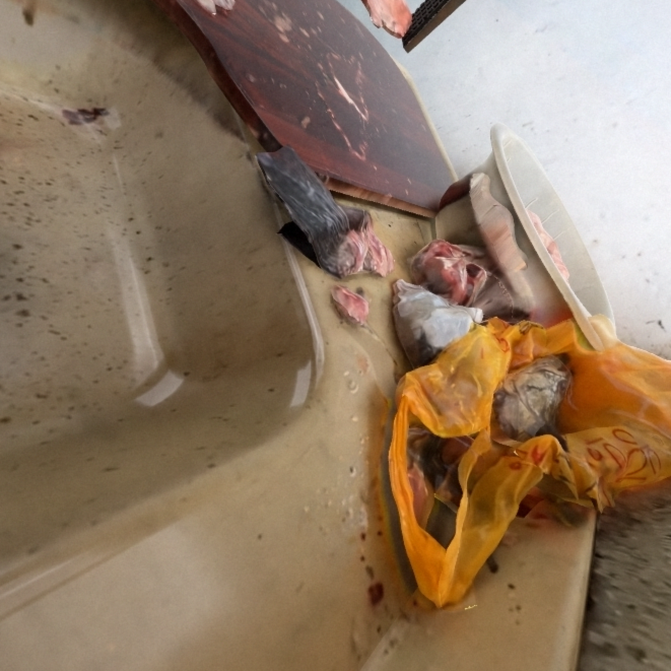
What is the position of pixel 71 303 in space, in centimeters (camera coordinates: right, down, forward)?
(-15.7, -2.4, 24.0)

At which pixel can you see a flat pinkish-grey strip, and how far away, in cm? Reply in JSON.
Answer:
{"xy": [494, 230], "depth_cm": 29.0}

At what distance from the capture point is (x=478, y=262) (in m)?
0.312

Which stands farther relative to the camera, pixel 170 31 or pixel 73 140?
pixel 73 140

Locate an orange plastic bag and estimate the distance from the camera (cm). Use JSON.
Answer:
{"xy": [632, 415], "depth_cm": 24.2}

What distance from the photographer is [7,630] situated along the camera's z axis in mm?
112

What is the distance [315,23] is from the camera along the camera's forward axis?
314mm

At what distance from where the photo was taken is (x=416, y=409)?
21.8 cm

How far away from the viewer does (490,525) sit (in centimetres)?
20.8

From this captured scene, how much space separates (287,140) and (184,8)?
8.8cm

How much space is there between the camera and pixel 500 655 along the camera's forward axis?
157 millimetres

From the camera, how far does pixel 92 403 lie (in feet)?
0.753

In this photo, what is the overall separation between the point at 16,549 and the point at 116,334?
0.497 ft

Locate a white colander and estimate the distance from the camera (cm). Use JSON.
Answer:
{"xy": [546, 282], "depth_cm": 27.8}

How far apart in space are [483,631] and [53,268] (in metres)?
0.315

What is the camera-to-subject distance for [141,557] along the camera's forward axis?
133 millimetres

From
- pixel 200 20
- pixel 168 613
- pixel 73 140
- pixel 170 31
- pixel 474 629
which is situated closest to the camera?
pixel 168 613

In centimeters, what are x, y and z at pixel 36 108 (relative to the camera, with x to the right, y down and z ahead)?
(-20.1, -16.3, 26.1)

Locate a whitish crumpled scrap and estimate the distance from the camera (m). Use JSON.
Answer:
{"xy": [425, 332], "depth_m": 0.249}

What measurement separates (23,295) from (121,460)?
0.412 feet

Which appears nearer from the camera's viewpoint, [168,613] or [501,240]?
[168,613]
